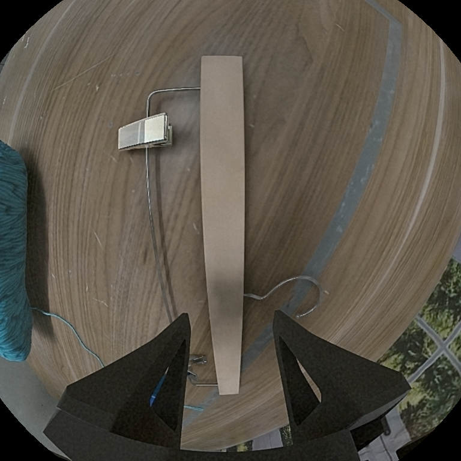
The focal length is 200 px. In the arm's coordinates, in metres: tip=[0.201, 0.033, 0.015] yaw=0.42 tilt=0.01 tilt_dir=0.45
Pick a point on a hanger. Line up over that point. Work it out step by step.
Hanger: pixel (229, 203)
Spot straight below the gripper: (229, 281)
Error right in the picture ~ 0.000 m
Error up in the picture ~ 0.057 m
Picture right, in the arm's axes = (cos(yaw), sin(yaw)) = (cos(0.42), sin(0.42)) = (0.913, 0.408)
Picture up, in the arm's axes = (-sin(yaw), cos(yaw)) = (-0.408, 0.913)
Move = error right * picture right + error up * picture up = 0.000 * (0.913, 0.408) + 0.057 * (-0.408, 0.913) = (-0.023, 0.052) m
Target = tip + move = (0.201, 0.033) + (-0.023, 0.052) = (0.178, 0.085) m
Length of the move = sqrt((-0.023)**2 + 0.052**2) = 0.057 m
Lined up before the move (within 0.02 m)? 0.057 >= 0.02, so no
